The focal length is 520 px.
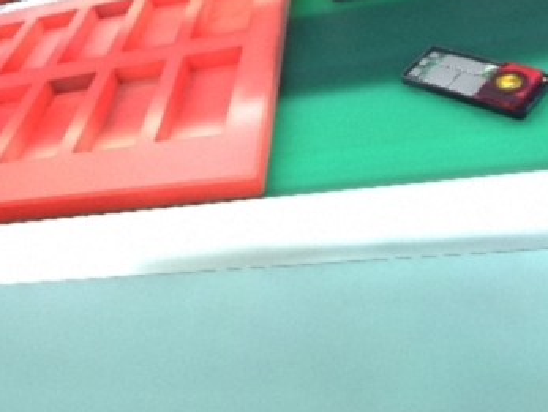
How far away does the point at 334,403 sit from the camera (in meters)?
0.28

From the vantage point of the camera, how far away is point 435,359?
285 mm

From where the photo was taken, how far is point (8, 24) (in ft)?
2.35

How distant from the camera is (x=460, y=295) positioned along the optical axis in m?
0.30

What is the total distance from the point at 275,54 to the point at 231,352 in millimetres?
301

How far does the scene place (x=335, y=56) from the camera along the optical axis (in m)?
0.51

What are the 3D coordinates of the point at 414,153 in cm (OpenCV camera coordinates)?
(10.8, -4.0, 40.2)

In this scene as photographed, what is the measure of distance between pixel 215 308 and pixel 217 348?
0.03m

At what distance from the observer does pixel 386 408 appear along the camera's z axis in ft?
0.90

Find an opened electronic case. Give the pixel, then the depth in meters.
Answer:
(442,74), 0.441 meters

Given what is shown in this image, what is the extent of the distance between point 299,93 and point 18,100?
343mm

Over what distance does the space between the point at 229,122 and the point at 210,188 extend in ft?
0.23

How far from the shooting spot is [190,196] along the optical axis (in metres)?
0.42

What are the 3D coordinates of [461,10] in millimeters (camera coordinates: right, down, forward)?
(183, -191, 510)

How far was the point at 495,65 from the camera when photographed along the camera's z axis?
43.6cm
